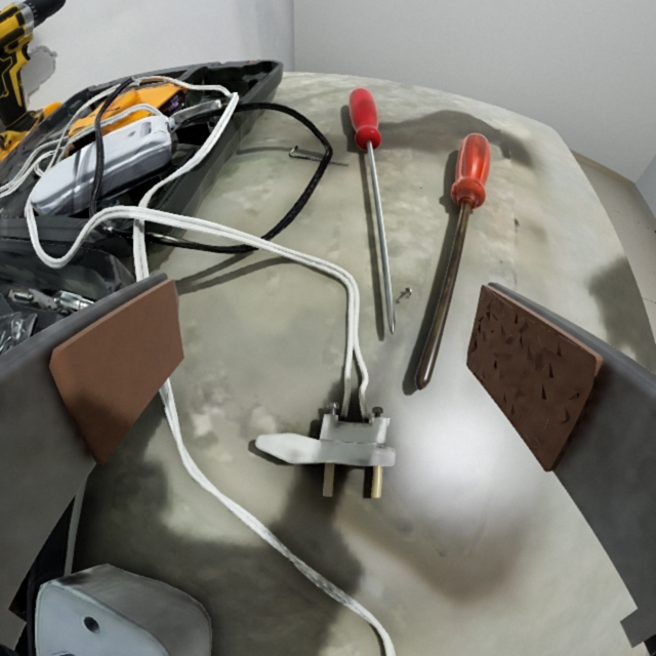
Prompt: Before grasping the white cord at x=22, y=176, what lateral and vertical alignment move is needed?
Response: 30.4 cm left, 10.0 cm up

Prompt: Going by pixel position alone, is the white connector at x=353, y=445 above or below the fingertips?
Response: below

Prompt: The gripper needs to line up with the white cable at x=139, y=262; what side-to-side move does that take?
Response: 7.7 cm left

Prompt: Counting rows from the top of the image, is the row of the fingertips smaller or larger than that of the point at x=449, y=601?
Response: smaller

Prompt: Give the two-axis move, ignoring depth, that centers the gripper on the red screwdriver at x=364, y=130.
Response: 3.1 cm right, 9.3 cm up

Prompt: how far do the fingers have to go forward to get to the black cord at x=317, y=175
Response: about 15.6 cm

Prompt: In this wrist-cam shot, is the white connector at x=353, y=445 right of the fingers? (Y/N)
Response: Y

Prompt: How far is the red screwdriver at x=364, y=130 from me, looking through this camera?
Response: about 21.8 cm

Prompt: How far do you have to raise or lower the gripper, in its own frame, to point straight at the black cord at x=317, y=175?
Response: 5.3 cm up

